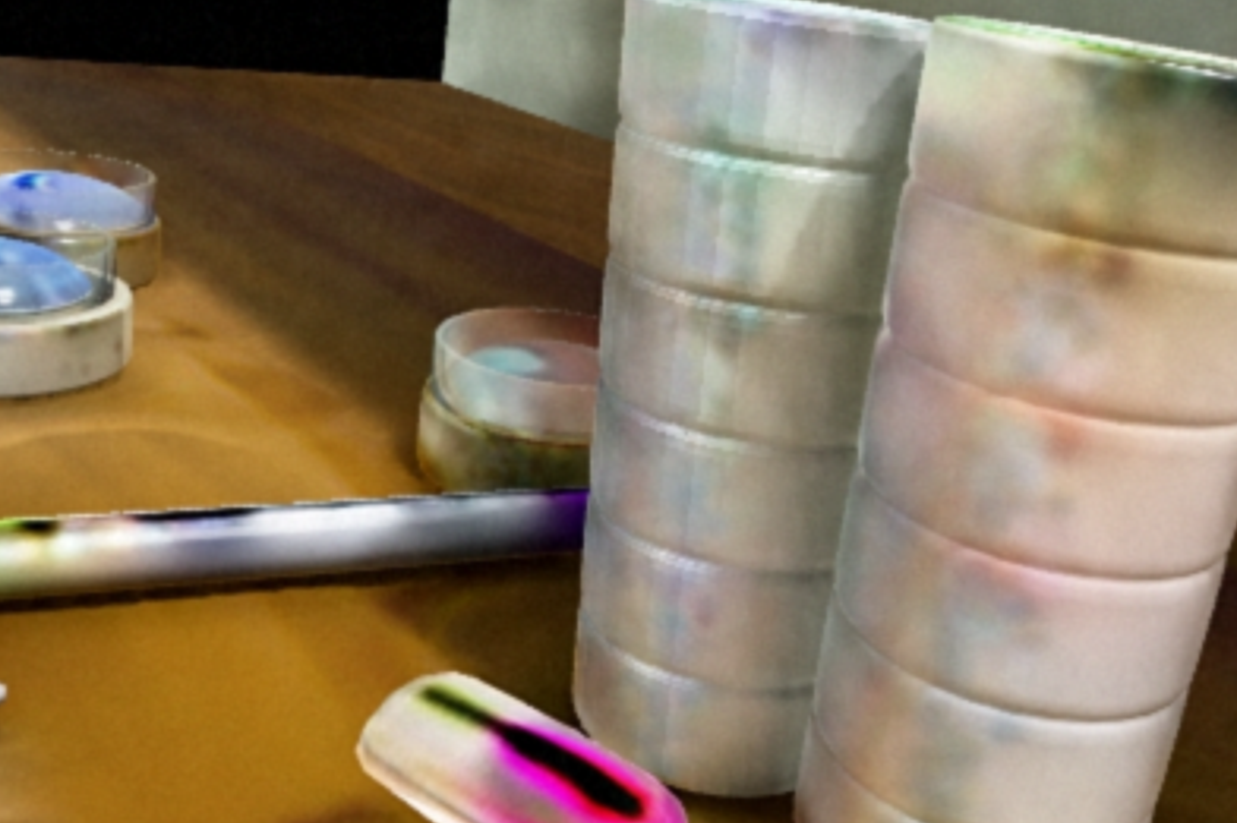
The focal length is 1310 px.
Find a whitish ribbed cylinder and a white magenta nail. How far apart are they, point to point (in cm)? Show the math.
Whitish ribbed cylinder: pixel (1046, 622), depth ≈ 9.6 cm
White magenta nail: pixel (572, 793), depth ≈ 8.6 cm
Difference across the image ≈ 3.5 cm
Depth difference = 9.6 − 8.6 = 1.0 cm
Straight-line distance = √(difference across the image² + depth difference²) = √(3.5² + 1.0²) = 3.6 cm
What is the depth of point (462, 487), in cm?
17.7
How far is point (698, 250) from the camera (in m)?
0.108
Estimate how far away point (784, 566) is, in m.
0.116
